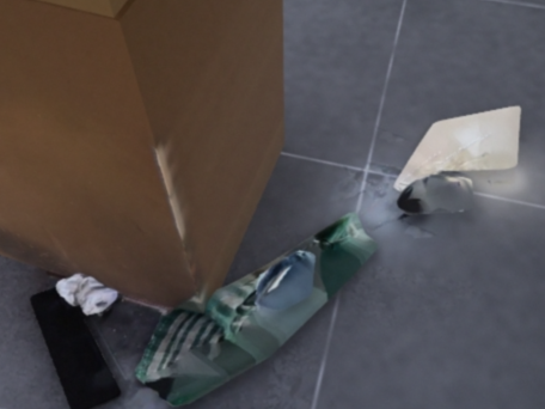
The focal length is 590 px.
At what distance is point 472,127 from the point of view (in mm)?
746

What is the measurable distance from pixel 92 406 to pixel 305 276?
0.245m

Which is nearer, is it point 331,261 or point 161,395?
point 161,395

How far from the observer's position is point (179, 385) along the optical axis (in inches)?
22.13

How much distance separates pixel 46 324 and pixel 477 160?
0.523m

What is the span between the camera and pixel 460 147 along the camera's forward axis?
0.730 meters

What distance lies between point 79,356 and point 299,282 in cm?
23.6

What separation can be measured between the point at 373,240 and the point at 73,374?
1.156 ft

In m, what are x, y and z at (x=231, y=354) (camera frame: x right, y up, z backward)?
(-0.040, -0.146, -0.574)

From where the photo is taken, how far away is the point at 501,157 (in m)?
0.703

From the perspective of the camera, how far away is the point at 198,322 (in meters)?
0.605

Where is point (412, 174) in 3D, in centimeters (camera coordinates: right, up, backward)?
(17.1, 3.7, -72.3)

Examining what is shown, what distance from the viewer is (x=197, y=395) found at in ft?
1.846

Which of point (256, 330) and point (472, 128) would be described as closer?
point (256, 330)

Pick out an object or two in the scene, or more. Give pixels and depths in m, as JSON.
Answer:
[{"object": "pale board", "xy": [469, 134], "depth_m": 0.740}, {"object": "black phone", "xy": [96, 380], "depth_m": 0.583}, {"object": "crumpled white tissue", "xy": [95, 298], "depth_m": 0.617}]

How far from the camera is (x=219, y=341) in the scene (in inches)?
23.07

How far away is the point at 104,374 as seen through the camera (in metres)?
0.587

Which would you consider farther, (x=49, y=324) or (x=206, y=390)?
(x=49, y=324)
